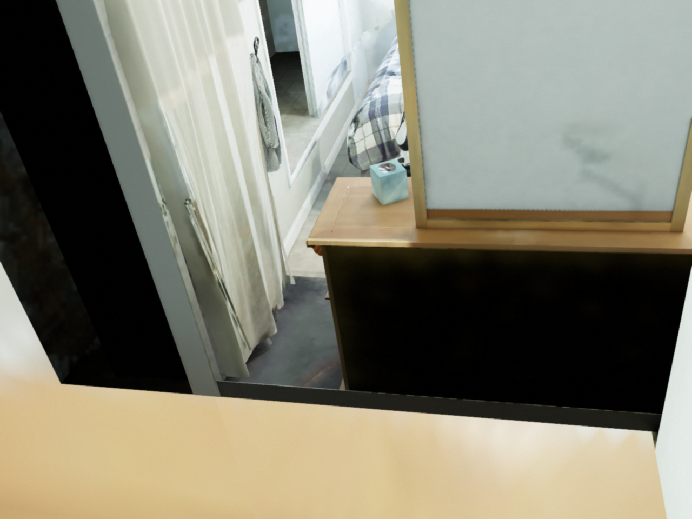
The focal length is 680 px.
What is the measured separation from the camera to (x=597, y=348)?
2.561 m

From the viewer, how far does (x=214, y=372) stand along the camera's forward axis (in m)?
3.103

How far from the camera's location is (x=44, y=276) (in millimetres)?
3247

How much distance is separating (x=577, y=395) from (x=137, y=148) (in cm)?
193.1

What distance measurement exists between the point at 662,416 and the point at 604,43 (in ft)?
4.551

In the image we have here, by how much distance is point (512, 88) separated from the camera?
2107 mm

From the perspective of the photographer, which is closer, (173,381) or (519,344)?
(519,344)

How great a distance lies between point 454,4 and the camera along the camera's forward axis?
6.479 ft

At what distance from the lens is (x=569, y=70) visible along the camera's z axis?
203.2cm

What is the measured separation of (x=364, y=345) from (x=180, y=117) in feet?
3.776

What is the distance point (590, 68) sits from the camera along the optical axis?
79.39 inches

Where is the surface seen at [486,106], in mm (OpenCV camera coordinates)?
(445, -484, 2163)

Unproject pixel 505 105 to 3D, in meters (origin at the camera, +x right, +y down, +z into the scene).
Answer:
(0.501, -0.484, 2.147)

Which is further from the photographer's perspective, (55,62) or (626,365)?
(626,365)

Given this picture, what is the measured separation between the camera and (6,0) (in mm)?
2238

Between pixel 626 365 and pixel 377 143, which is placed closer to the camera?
pixel 626 365

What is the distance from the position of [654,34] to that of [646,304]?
3.101ft

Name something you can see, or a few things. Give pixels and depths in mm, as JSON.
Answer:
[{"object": "light blue tissue box", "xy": [383, 177], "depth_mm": 2633}]
